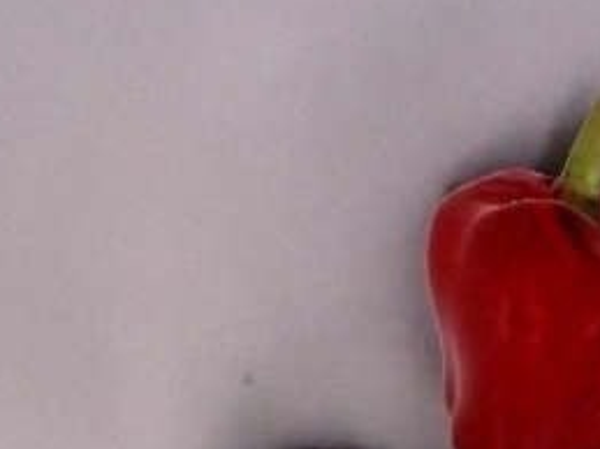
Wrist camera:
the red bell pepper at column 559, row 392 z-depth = 0.071 metres
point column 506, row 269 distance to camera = 0.073 metres
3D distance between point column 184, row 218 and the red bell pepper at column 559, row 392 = 0.084 metres
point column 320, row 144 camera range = 0.112 metres
